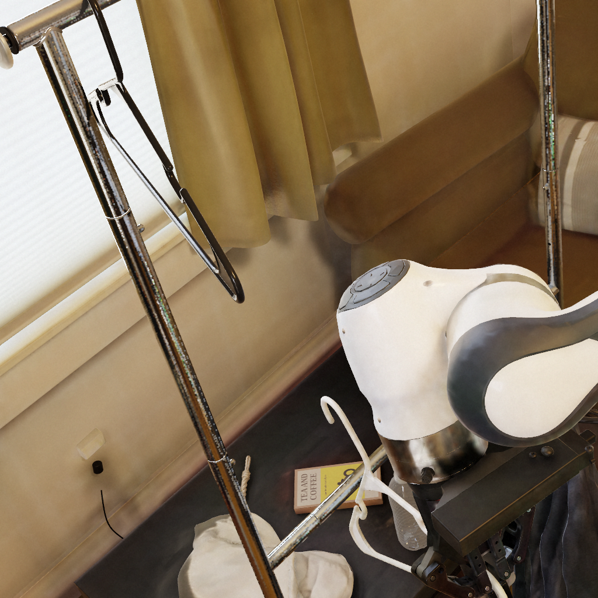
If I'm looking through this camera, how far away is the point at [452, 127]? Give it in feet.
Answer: 7.5
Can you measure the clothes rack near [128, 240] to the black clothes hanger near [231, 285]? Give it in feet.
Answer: 0.5
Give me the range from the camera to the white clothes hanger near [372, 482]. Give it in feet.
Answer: 3.3
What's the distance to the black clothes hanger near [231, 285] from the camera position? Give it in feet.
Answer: 2.4
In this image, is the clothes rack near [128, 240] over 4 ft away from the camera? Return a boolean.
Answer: False
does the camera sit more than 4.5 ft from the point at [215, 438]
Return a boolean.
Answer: False
